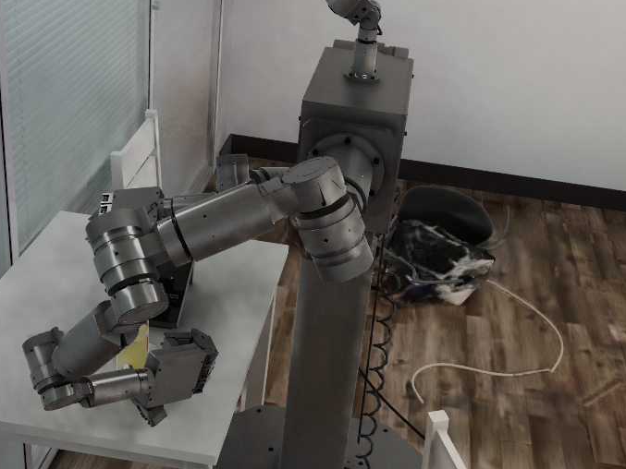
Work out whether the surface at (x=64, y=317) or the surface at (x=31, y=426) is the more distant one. That's the surface at (x=64, y=317).
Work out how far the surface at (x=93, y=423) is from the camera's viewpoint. About 1.67 m.
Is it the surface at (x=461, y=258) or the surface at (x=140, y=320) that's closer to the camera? Should be the surface at (x=140, y=320).
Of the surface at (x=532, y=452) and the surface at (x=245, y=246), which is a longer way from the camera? The surface at (x=532, y=452), I'd say.
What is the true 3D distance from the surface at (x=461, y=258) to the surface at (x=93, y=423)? Straight line: 2.26 m.
